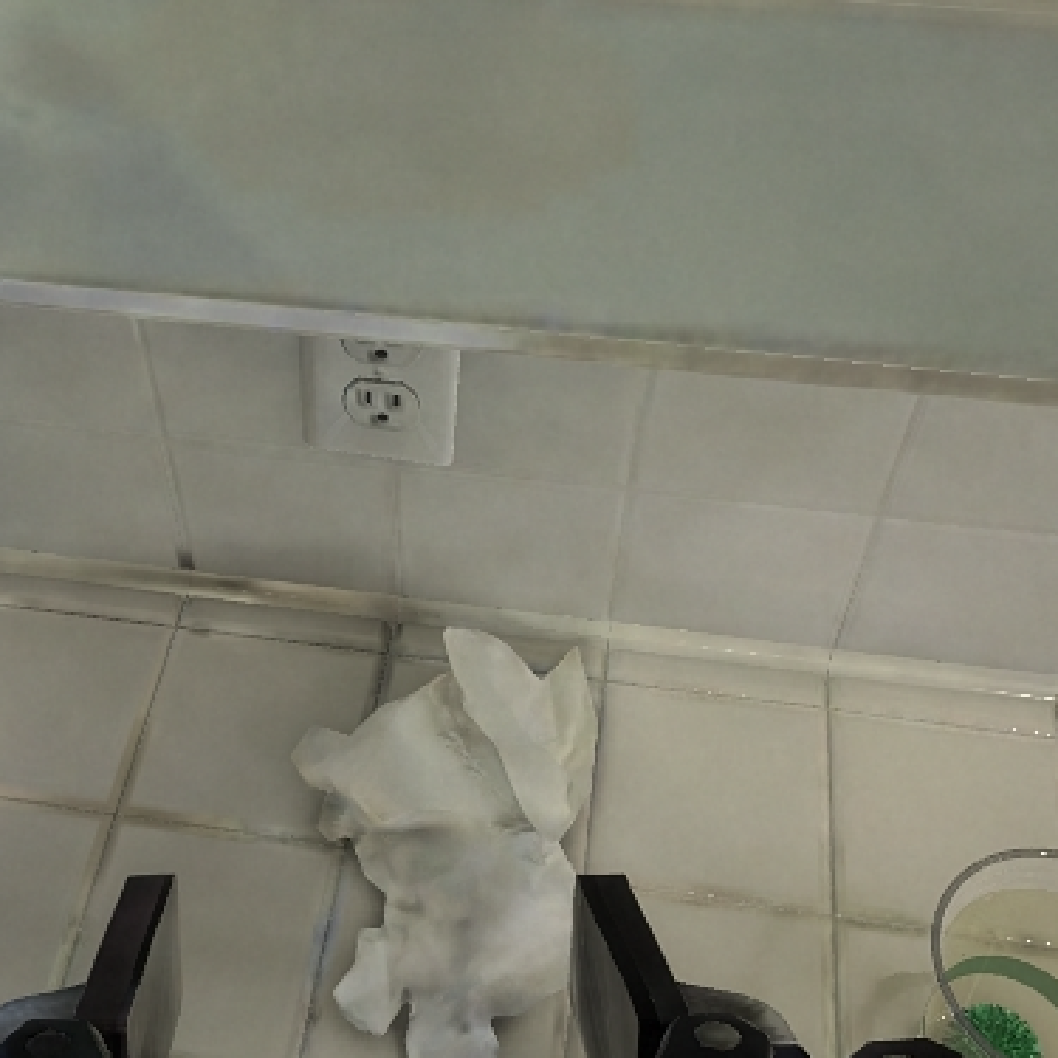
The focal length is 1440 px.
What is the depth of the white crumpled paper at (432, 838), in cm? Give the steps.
Real size ≈ 18.9 cm
Edges: (408, 1051), (457, 629)
Size in pixels = √((457 − 408)² + (1051 − 629)²) = 425 px
Distance = focal length × real size ÷ size in pixels = 1440 × 18.9 ÷ 425 = 64.0 cm
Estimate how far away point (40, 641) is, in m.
0.76
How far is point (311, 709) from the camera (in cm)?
72.5
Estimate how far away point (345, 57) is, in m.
0.16
